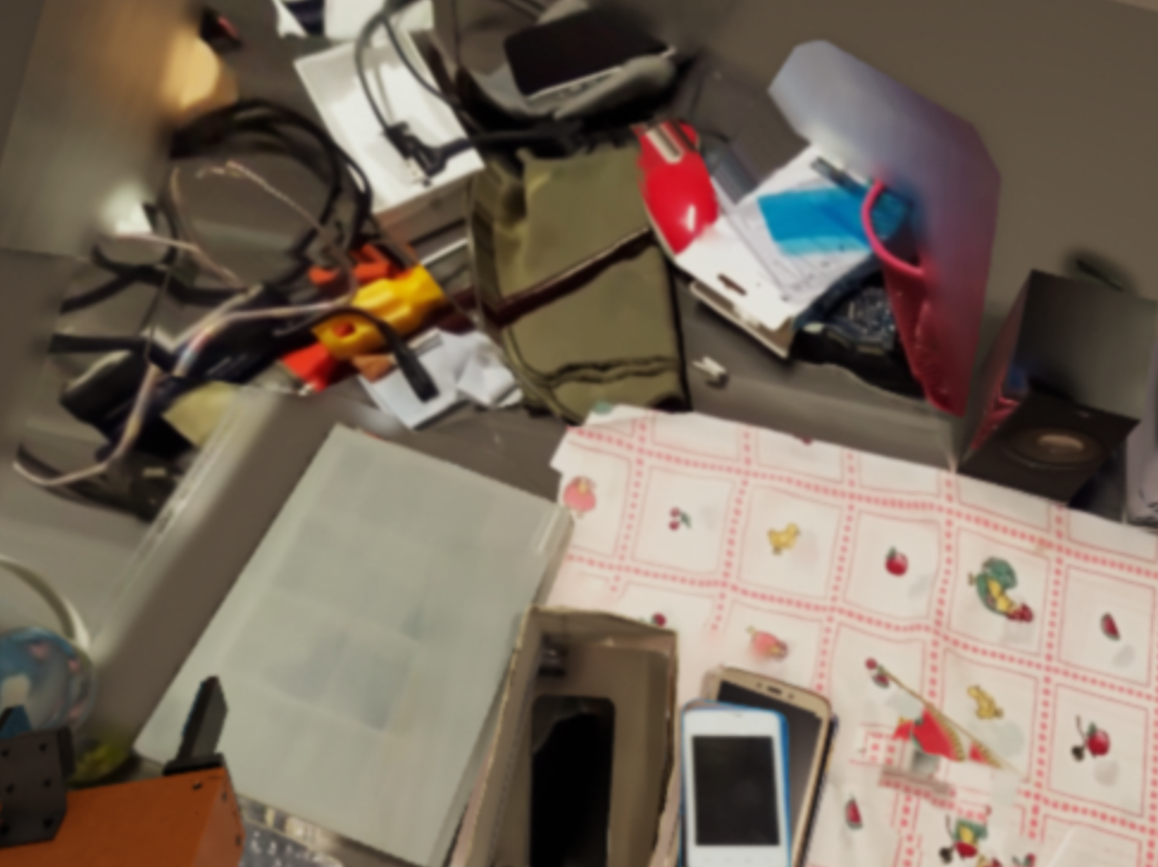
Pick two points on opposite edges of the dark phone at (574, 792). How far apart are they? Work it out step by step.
Real span ≈ 5.5 cm
Edges: (527, 790), (612, 795)
Apparent span = √((612 - 527)² + (795 - 790)²) = 85 px
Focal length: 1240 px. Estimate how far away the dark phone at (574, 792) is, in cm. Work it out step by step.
Depth = focal length × real span / apparent span = 1240 × 5.5 / 85 = 80.2 cm
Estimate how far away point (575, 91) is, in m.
1.037
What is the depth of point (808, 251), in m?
0.955
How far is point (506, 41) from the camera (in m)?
1.053
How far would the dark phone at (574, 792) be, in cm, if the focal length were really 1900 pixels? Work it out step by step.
Depth = focal length × real span / apparent span = 1900 × 5.5 / 85 = 122.9 cm
